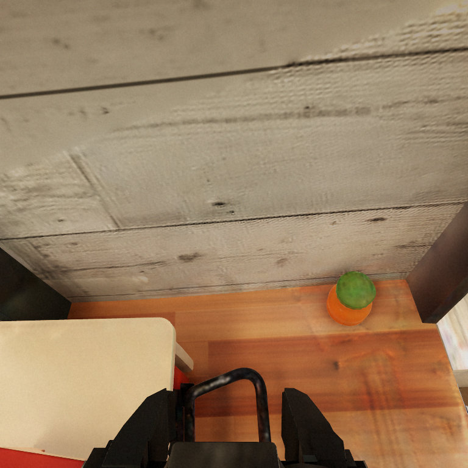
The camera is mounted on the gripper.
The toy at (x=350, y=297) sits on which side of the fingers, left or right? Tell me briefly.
Right for the toy at (x=350, y=297).
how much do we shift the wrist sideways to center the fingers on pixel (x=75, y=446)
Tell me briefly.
Looks like 3.3 in to the left.
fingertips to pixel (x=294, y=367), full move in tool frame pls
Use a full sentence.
You'd move 2.2 in to the right, 2.1 in down and 5.1 in forward.
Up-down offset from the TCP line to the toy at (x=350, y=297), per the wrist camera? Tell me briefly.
0.5 in up in the wrist view.
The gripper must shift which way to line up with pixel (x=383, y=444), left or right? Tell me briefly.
I'd say right.
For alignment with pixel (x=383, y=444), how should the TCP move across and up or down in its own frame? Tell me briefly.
It's 4.6 in to the right and 3.7 in down.
